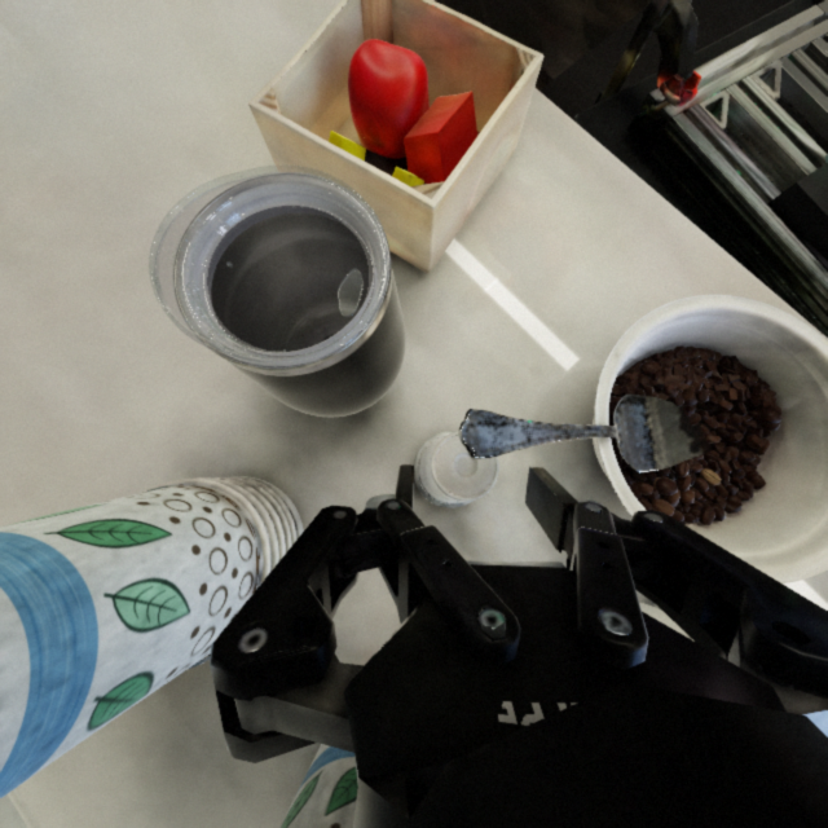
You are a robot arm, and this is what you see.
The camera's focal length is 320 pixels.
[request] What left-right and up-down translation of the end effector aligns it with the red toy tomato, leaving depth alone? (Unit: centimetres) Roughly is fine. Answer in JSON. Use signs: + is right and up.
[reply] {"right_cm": -4, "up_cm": 23}
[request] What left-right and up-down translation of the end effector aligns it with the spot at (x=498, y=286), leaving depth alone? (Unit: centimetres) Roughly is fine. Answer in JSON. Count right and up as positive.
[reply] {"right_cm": 4, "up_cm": 11}
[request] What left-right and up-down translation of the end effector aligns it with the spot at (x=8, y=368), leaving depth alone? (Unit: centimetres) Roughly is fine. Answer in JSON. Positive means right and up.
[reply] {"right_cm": -32, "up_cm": 5}
